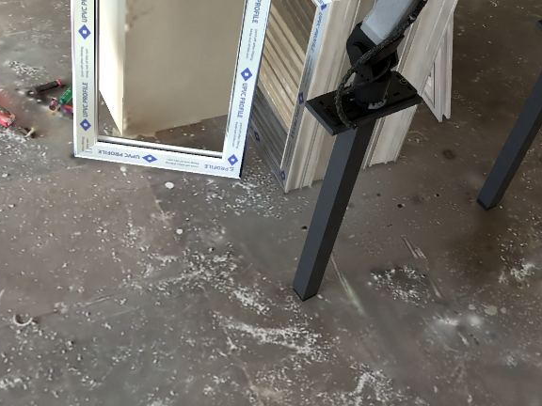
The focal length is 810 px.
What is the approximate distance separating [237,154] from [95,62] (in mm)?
418

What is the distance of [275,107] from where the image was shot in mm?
2266

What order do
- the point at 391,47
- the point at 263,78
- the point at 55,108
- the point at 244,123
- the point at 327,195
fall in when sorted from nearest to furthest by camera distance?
the point at 391,47 < the point at 327,195 < the point at 244,123 < the point at 55,108 < the point at 263,78

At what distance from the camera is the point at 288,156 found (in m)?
2.05

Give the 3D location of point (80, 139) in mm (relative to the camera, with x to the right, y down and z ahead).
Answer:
(-476, -159, 2052)

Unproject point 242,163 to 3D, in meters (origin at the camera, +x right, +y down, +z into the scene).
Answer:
(-0.074, -0.100, 2.090)

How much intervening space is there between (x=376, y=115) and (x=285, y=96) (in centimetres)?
88.8

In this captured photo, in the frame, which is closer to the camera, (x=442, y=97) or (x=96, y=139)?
(x=96, y=139)

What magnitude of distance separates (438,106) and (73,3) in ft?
3.58

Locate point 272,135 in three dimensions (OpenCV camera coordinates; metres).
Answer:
(0.004, -0.183, 2.217)

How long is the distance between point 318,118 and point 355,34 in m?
0.16

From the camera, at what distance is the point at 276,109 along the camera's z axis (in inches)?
89.07

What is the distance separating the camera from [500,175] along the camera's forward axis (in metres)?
2.10

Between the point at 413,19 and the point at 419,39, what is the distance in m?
0.64

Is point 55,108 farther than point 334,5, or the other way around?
point 55,108

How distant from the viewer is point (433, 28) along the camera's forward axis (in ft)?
6.25

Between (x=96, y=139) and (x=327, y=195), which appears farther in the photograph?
(x=96, y=139)

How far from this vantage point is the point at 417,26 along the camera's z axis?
1.88m

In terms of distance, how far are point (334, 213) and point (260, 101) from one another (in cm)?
72.3

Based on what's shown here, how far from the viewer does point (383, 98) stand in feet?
4.72

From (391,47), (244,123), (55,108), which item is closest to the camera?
(391,47)

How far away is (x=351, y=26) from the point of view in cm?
176.0

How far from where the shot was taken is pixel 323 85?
1865mm
